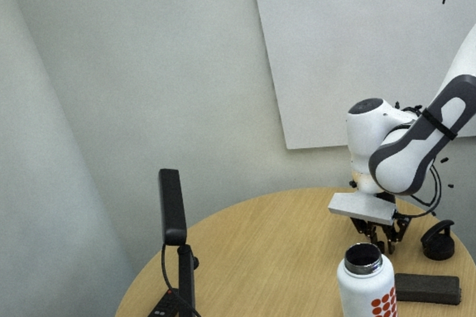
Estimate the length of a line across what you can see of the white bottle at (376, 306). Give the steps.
Real size ≈ 8.7 cm
Opposite edges: (343, 312), (396, 303)
Size in pixels = sqrt((396 - 343)^2 + (312 - 303)^2) = 54 px
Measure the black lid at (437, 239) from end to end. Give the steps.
Real size ≈ 8.0 cm
Opposite edges: (437, 222), (437, 260)
Size in pixels = 260 - 222 = 38 px
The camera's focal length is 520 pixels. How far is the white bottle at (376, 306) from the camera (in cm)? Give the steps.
Distance = focal length * real size / size in pixels = 520 * 8.7 / 54 = 83.8 cm
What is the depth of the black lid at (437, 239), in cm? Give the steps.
Distance = focal length * real size / size in pixels = 520 * 8.0 / 38 = 109.5 cm
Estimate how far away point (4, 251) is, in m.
1.211
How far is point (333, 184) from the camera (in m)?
1.444
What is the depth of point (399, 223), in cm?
108.4
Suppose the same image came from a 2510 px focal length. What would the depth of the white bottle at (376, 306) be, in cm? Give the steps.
Distance = focal length * real size / size in pixels = 2510 * 8.7 / 54 = 404.4 cm
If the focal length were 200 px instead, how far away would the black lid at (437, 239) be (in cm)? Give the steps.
Distance = focal length * real size / size in pixels = 200 * 8.0 / 38 = 42.1 cm
